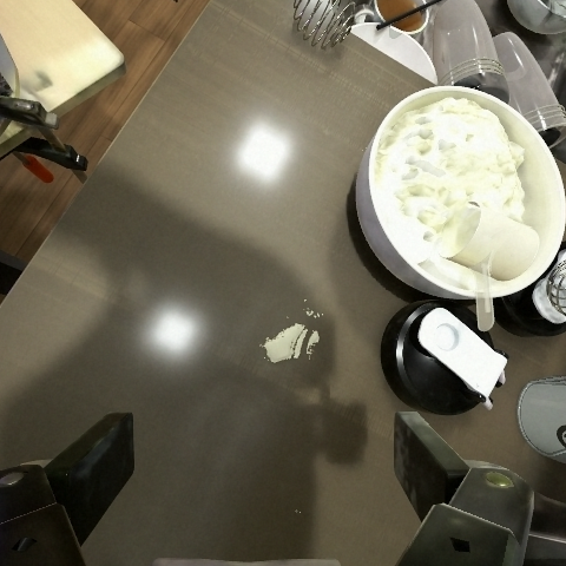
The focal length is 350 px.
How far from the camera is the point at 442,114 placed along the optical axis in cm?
26.9

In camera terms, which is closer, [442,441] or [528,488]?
[528,488]

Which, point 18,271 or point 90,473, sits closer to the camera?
point 90,473

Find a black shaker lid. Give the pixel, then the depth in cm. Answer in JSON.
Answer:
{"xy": [455, 381], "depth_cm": 27.2}

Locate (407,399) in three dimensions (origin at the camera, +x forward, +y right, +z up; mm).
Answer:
(285, 100, -93)

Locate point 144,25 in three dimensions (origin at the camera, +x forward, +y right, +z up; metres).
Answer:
(1.327, -0.516, 0.956)

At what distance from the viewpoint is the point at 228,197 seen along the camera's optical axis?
298 mm

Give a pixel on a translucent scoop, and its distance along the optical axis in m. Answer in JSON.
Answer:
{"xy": [493, 244], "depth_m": 0.248}

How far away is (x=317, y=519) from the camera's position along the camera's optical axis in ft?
0.879

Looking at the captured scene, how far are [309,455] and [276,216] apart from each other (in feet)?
0.642

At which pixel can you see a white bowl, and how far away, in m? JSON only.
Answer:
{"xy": [547, 176], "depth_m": 0.289}

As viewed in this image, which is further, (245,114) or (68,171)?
(68,171)

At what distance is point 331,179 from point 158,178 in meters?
0.149

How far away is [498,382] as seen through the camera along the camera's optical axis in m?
0.290

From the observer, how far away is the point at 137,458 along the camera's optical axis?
0.821 ft

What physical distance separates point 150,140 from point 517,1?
70.5cm

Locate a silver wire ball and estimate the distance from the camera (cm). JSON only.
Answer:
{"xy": [547, 287], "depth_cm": 28.1}

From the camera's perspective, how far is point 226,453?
0.263m

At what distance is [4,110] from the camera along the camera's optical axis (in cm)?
41.5

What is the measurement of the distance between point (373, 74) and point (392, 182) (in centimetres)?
15.2

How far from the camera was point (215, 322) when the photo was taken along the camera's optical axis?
0.912 feet
